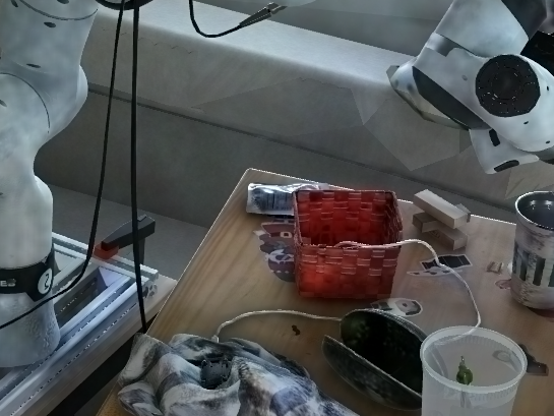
The distance from the camera to the silver tumbler at <539, 219> is 2.64 m.
Depth comparison of the striped cloth at <170, 382> and the wooden block at <452, 213>: the farther is the wooden block.
In the depth comparison of the spot at <122, 180> and the spot at <406, 334>, the closer one is the spot at <406, 334>.
From the camera's viewpoint, the farther of the spot at <356, 116> and the black oval container at <395, 374> is the spot at <356, 116>.
Of the spot at <139, 352> and the spot at <170, 274>, the more remote from the camera is the spot at <170, 274>.
The spot at <536, 85> has a depth from the camera of 2.28 m.
The z-distance from the camera to the spot at <420, 306> is 2.61 m.
